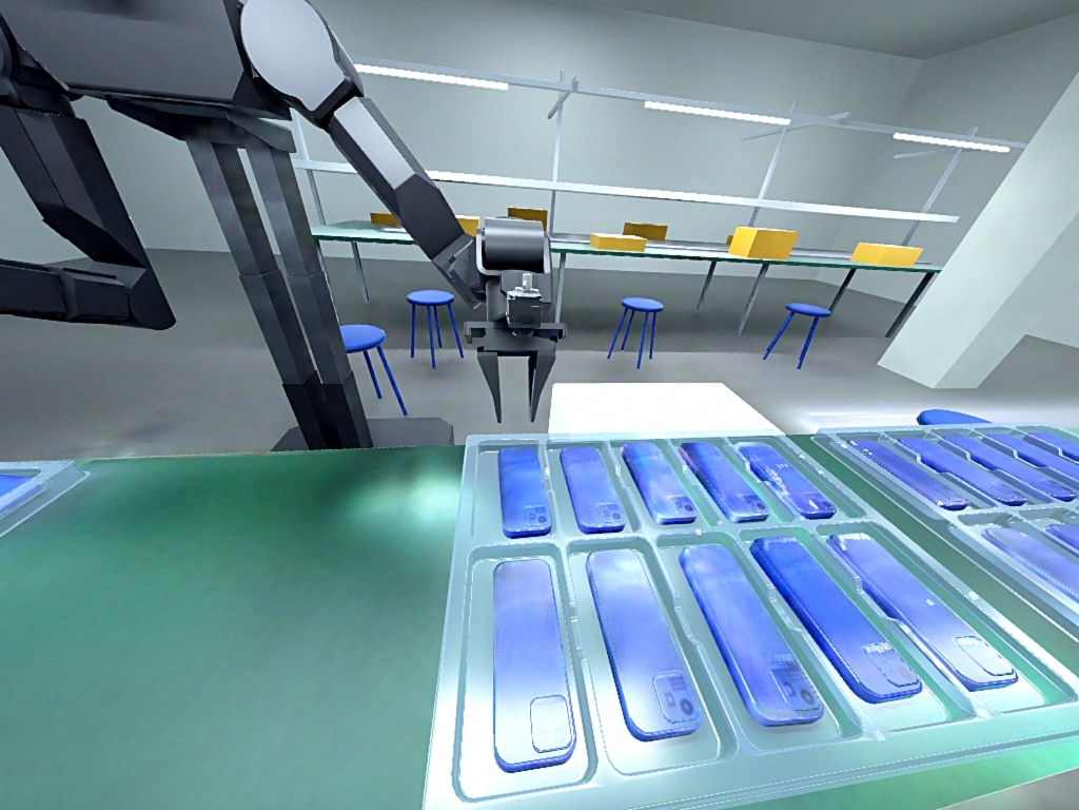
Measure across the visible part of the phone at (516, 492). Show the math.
Real size: about 5.2 cm
Edge pixels: (499, 494), (545, 491)
Size in pixels = sqrt((545 - 499)^2 + (494 - 491)^2) = 46 px
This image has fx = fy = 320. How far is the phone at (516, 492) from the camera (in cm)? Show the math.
Distance = focal length * real size / size in pixels = 320 * 5.2 / 46 = 36.2 cm
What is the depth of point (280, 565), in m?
0.292
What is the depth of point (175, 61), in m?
0.439
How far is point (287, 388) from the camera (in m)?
0.839
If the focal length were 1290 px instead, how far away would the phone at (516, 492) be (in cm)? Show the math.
Distance = focal length * real size / size in pixels = 1290 * 5.2 / 46 = 145.8 cm
